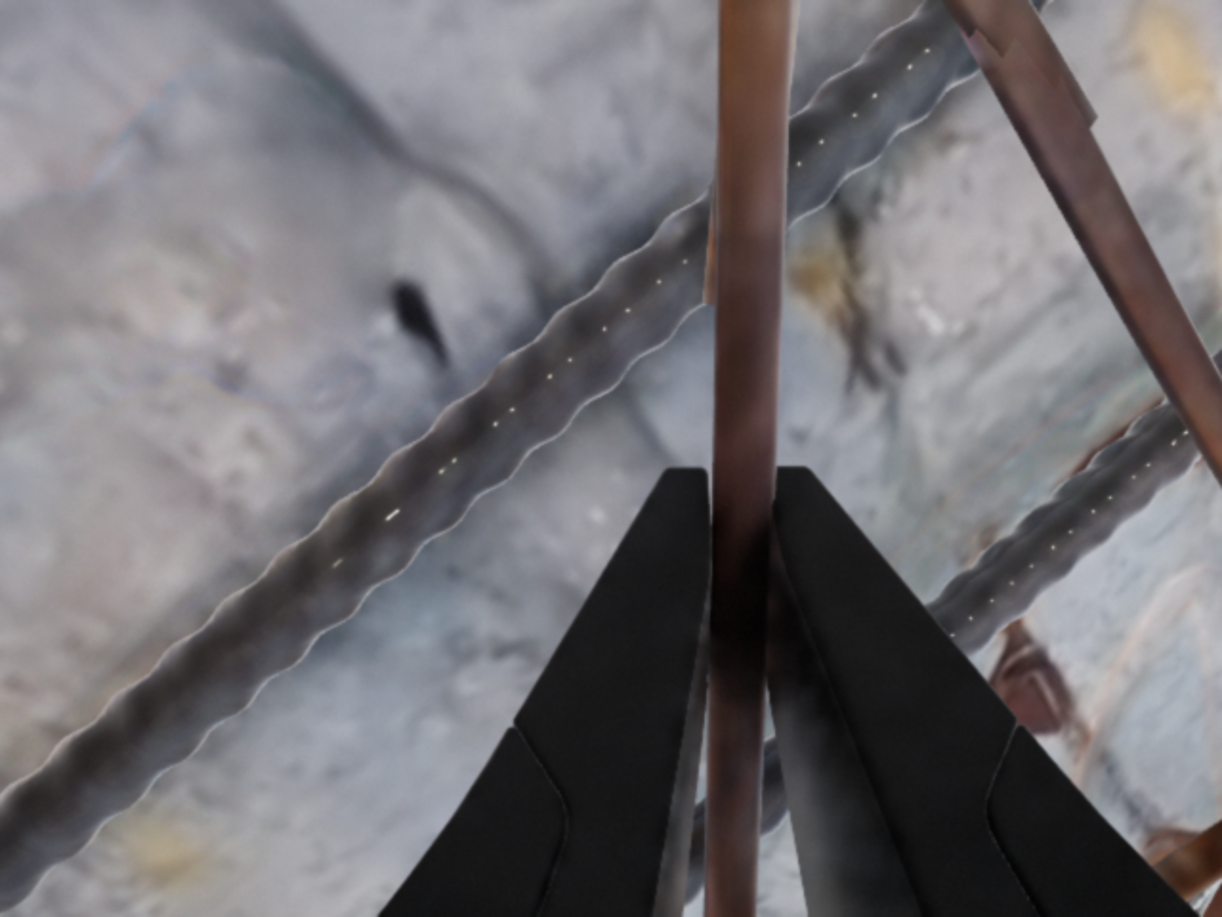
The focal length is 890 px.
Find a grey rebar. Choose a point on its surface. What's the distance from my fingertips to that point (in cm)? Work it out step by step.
Where the fingertips would meet: pixel (725, 506), depth: about 8.9 cm
Grey rebar: pixel (69, 791), depth: about 10.3 cm
Forward = object depth - fingertip depth = 10.3 - 8.9 = 1.4 cm
Right of the fingertips: about -7.5 cm
Down from the fingertips: about 3.4 cm
Straight-line distance = sqrt(forward^2 + right^2 + down^2) = sqrt(1.4^2 + (-7.5)^2 + 3.4^2) = 8.4 cm
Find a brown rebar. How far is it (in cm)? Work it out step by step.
Location: (980, 600)
Opposite edges: (1045, 502), (1089, 553)
Apparent size = sqrt((1089 - 1045)^2 + (553 - 502)^2) = 67 px
True size: about 1.1 cm
Distance from the camera = focal length * true size / apparent size = 890 * 1.1 / 67 = 14.6 cm
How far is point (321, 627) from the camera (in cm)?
10.7
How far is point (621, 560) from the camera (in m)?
0.070
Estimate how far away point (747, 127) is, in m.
0.067
